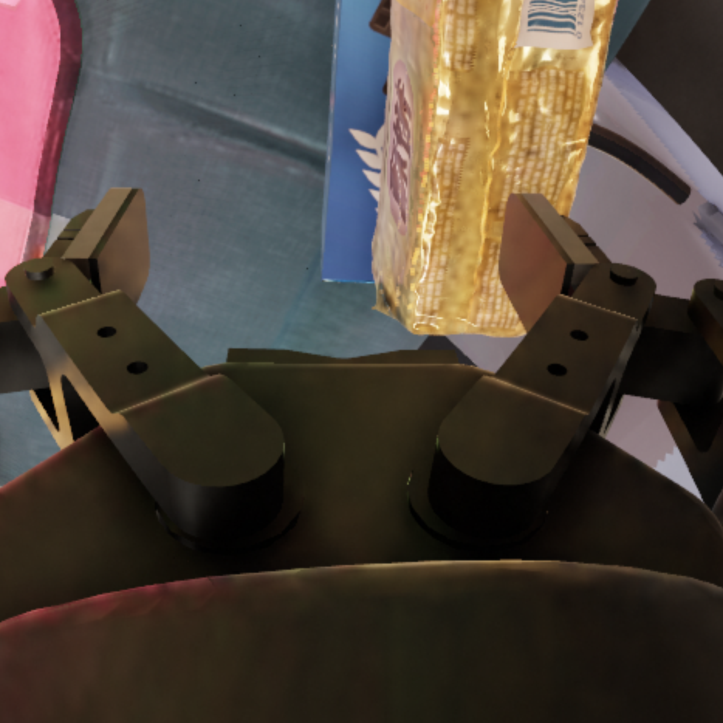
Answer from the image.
(1) How distant is the spot at pixel (551, 347) from the spot at pixel (555, 73)?
[A] 7 cm
[B] 11 cm
Solution: B
(2) How far is the spot at pixel (545, 262) from where the picture was taken?
[A] 35 cm
[B] 21 cm
[C] 13 cm
Solution: C
(3) whether the spot at pixel (307, 460) is farther from the viewer than the spot at pixel (688, 651)
[A] Yes
[B] No
Solution: A
(4) Which one is closer up, the spot at pixel (370, 211) or the spot at pixel (555, 73)?
[A] the spot at pixel (370, 211)
[B] the spot at pixel (555, 73)
Solution: B
(5) The spot at pixel (472, 11) or the spot at pixel (551, 347), farther from camera?
[A] the spot at pixel (551, 347)
[B] the spot at pixel (472, 11)
Solution: B
(6) Can you measure the spot at pixel (307, 460) to the spot at pixel (545, 262)?
[A] 4 cm
[B] 7 cm
Solution: B
(7) How far off is the spot at pixel (472, 11) from the spot at pixel (688, 651)?
[A] 6 cm
[B] 10 cm
[C] 16 cm
[D] 25 cm
Solution: C
